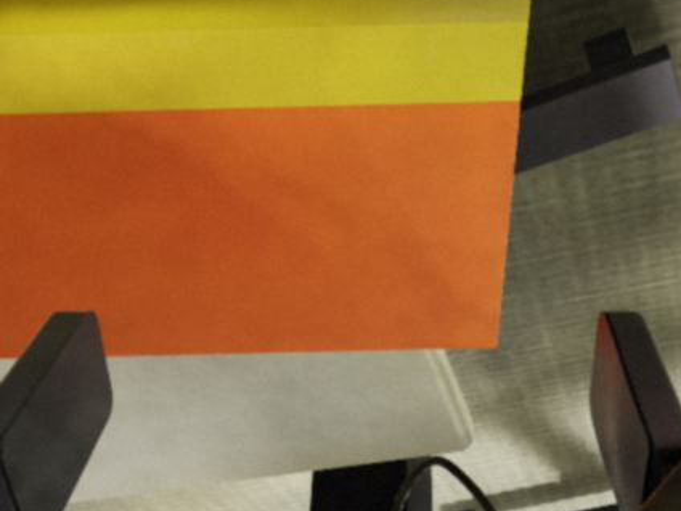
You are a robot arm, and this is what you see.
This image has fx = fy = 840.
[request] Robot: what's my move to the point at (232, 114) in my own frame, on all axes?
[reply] Left: 4.1 cm, up: 0.9 cm, forward: 10.0 cm.
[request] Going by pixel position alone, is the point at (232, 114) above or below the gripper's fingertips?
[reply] Above.
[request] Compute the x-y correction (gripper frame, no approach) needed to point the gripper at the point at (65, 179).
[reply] Left: 9.7 cm, down: 1.4 cm.
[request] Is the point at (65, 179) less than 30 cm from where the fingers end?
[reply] Yes.
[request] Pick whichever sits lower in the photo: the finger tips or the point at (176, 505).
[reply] The point at (176, 505).
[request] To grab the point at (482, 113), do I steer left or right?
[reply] Right.
